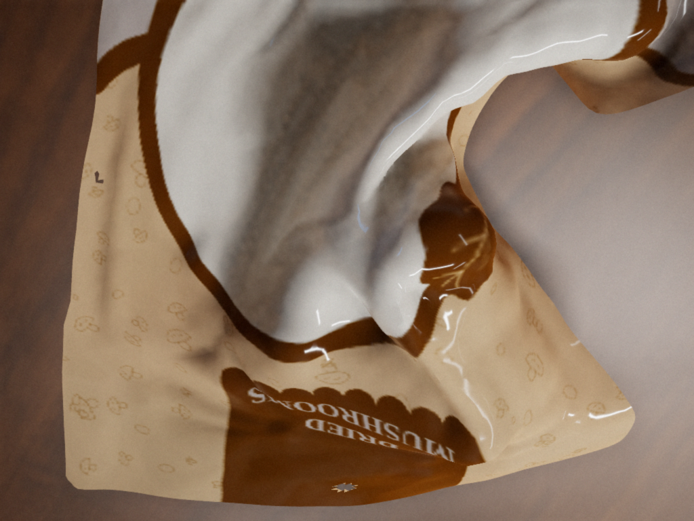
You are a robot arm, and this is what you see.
[INFO] the surface at [57, 123] range from camera: 18.0 cm
[INFO] estimated depth of the surface at [242, 143]: 18.1 cm
[INFO] line length the surface at [188, 336] to the surface at [242, 143]: 5.3 cm
